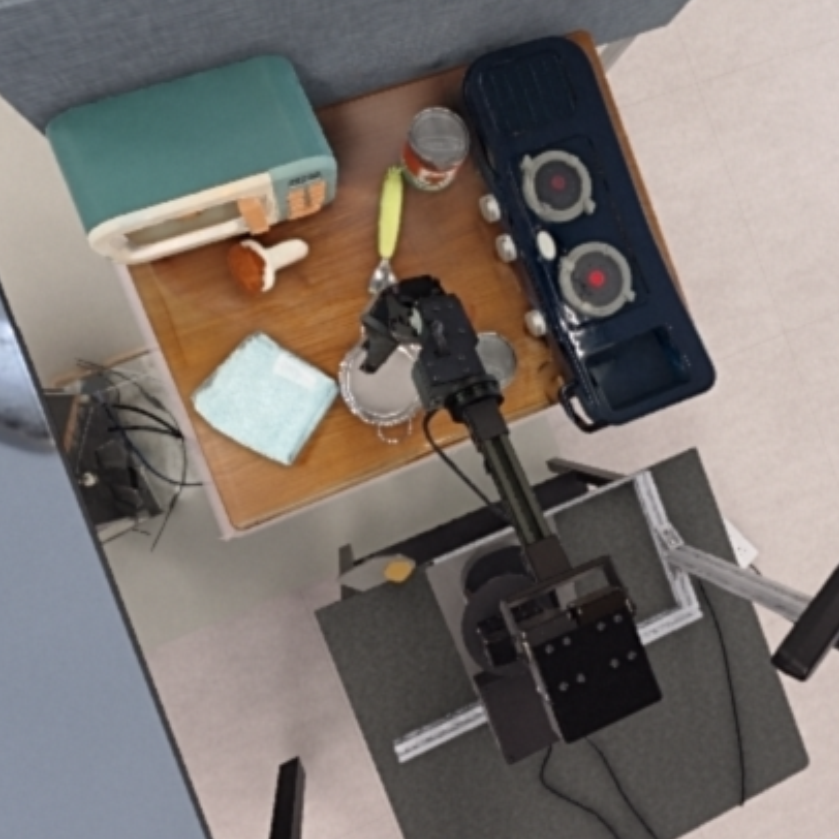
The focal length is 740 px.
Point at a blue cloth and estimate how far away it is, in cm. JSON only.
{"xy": [255, 412], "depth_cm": 78.9}
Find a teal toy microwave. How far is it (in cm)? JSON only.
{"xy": [218, 151], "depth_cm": 65.8}
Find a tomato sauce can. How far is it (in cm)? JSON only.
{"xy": [426, 162], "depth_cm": 76.6}
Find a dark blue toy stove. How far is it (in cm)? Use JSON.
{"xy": [581, 230], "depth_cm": 83.9}
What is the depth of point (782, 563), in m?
1.678
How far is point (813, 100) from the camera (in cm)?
171.6
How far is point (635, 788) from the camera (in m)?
0.923
